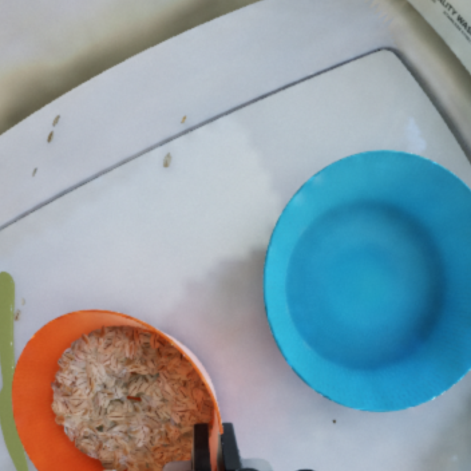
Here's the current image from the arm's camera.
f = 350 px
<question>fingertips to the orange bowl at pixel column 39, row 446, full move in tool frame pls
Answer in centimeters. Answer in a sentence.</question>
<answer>In the end effector's own frame, reaching the orange bowl at pixel column 39, row 446 takes a move of 9.8 cm to the left, 2.8 cm down and 1.5 cm forward.</answer>
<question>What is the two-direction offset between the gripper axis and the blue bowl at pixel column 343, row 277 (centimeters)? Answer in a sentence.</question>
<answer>You'd move 7.4 cm to the right and 7.2 cm up.</answer>
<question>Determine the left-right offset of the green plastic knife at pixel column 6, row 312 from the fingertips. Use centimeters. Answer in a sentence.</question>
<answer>It comes to 14.7 cm to the left.</answer>
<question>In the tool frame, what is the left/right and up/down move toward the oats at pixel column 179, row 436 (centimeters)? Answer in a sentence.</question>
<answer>The sideways and vertical offset from the gripper's axis to the oats at pixel column 179, row 436 is 1.7 cm to the left and 2.0 cm down.</answer>
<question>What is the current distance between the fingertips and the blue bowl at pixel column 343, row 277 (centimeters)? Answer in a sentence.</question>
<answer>It's 10.9 cm.</answer>
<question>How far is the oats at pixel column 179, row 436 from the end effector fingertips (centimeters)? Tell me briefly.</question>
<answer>4.0 cm away.</answer>
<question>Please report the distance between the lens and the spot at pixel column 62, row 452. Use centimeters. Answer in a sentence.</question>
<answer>It's roughly 15.5 cm from the lens.</answer>
